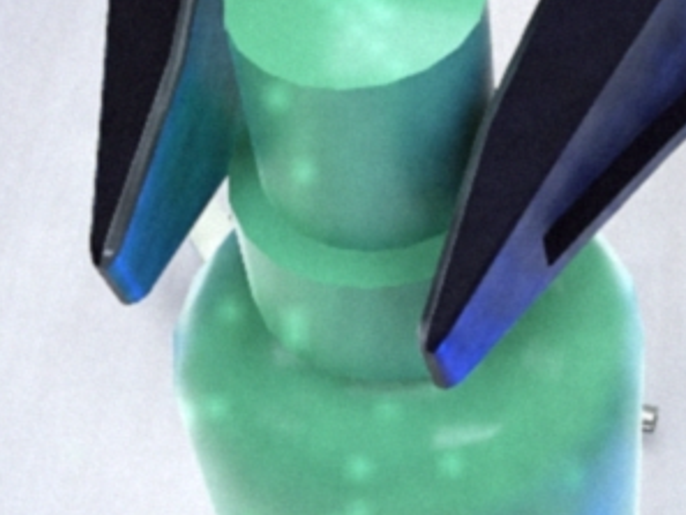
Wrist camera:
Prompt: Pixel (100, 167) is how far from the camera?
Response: Around 13.9 cm.

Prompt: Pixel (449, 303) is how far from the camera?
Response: Around 12.9 cm.

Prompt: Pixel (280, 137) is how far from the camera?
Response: Around 13.7 cm.

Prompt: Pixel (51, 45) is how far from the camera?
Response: Around 42.3 cm.

